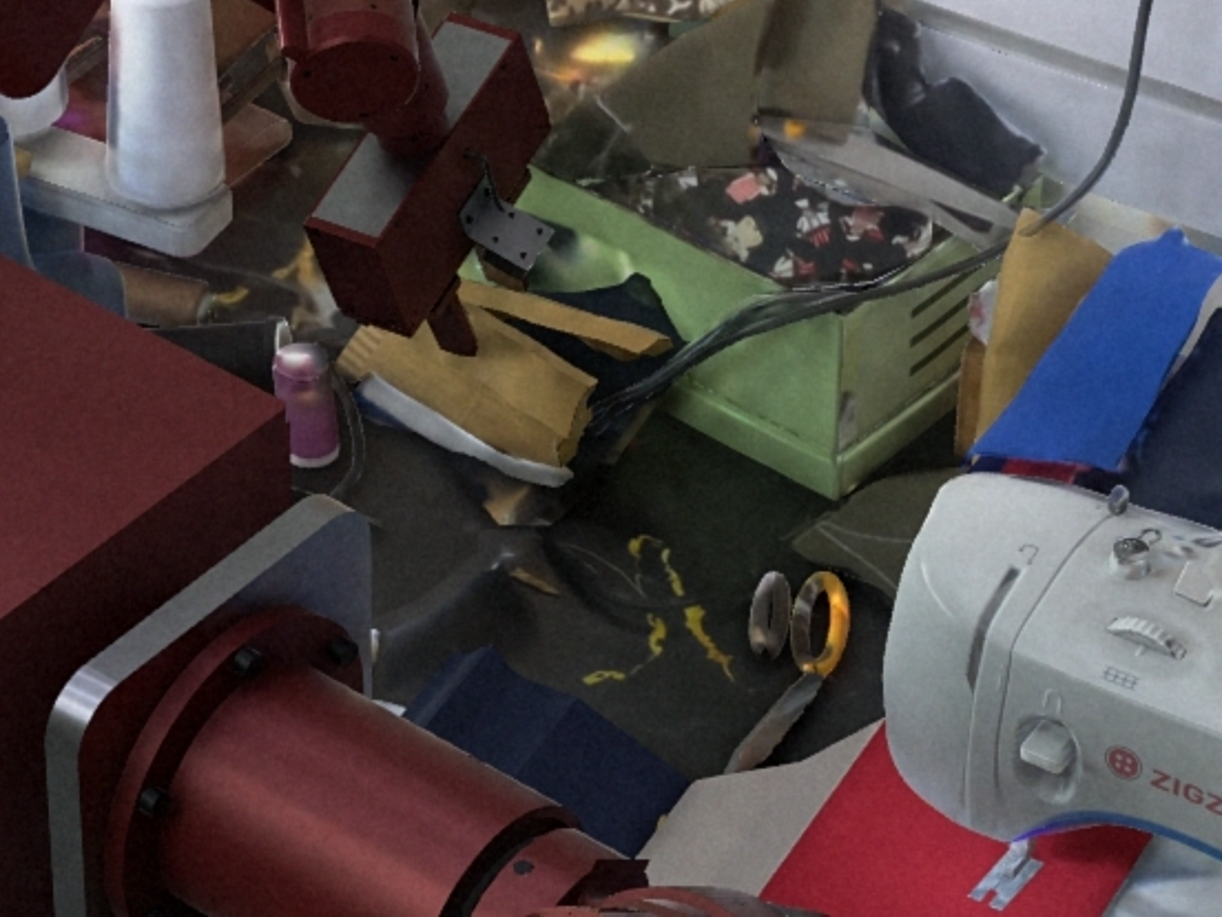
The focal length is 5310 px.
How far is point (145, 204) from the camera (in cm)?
255.9
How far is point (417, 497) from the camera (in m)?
2.677
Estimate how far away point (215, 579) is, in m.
1.832
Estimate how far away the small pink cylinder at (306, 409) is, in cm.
271.9
